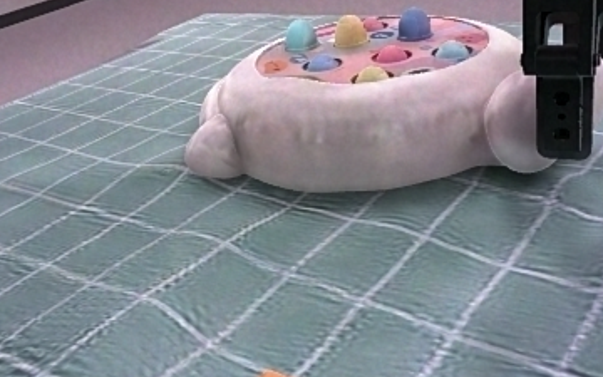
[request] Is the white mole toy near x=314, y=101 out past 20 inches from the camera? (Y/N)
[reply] N
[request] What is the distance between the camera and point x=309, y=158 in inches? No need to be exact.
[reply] 14 inches
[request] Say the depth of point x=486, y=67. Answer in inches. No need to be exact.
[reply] 14 inches
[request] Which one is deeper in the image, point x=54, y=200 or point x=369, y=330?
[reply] Point x=54, y=200
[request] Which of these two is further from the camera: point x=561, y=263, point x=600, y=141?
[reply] Point x=600, y=141
